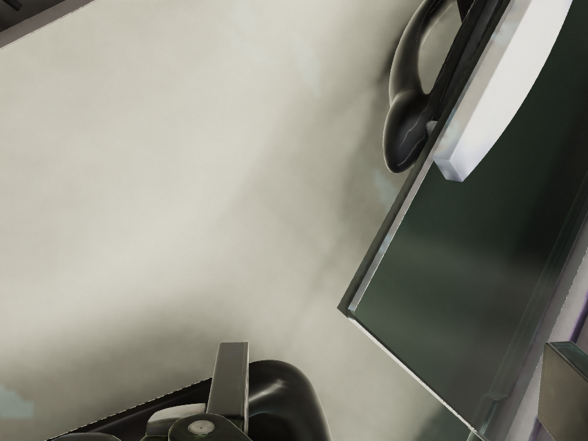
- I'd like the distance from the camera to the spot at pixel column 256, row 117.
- 0.215 meters
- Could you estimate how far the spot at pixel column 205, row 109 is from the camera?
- 0.200 meters
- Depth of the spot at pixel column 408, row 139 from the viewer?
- 0.218 meters
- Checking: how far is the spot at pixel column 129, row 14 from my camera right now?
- 0.177 meters
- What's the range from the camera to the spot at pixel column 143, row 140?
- 0.187 meters
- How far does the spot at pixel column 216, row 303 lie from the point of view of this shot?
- 0.217 meters
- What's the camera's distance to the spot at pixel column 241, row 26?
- 0.204 meters
